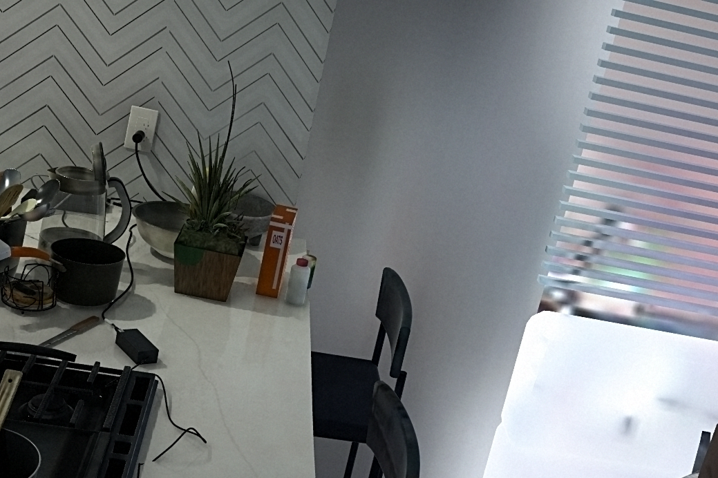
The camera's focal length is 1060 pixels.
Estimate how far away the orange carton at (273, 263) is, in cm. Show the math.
True size ≈ 24.7 cm
Edge pixels: (267, 296), (285, 205)
Size in the image = √((285 − 267)² + (296 − 205)²) = 93 px
Depth = focal length × true size ÷ size in the image = 1060 × 24.7 ÷ 93 = 281.5 cm
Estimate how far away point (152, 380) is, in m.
2.117
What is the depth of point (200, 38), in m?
3.058
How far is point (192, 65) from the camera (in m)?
3.080
